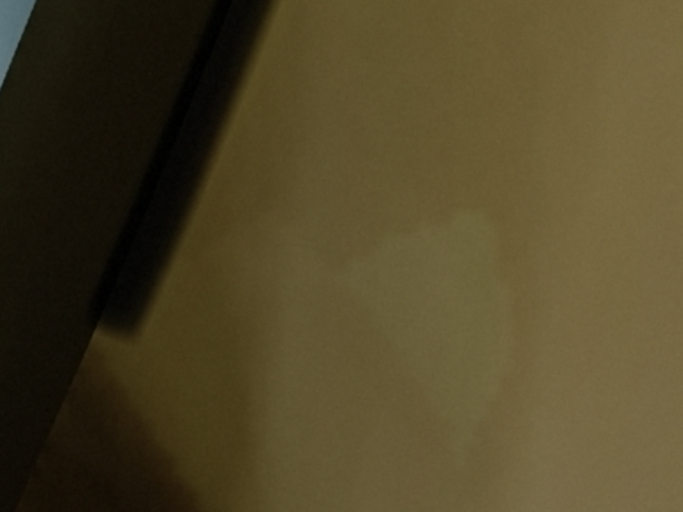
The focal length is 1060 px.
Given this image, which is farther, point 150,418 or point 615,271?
point 615,271

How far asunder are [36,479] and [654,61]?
0.071 m

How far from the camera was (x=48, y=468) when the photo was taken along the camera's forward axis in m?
0.079

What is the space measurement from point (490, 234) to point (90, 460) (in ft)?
0.137

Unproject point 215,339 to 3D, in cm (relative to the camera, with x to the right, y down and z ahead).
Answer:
(-1.0, 0.7, 8.4)

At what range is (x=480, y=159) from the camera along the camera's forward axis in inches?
3.77

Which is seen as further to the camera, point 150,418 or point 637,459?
point 637,459

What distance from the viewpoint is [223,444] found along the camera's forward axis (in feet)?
0.285

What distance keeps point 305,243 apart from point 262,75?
0.047ft

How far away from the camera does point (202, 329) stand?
0.083m

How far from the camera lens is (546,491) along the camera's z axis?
0.369 ft

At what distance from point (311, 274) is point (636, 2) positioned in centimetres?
4.3

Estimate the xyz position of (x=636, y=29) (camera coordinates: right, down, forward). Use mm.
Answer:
(29, -22, 104)

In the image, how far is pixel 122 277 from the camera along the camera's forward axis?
78 mm

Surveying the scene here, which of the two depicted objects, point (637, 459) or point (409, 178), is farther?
point (637, 459)

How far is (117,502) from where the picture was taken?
0.271ft

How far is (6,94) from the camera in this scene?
0.108 metres

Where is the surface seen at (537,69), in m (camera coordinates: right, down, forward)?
(0.018, -0.017, 0.097)

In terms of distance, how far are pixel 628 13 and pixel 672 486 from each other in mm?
56

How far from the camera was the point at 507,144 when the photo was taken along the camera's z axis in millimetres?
97
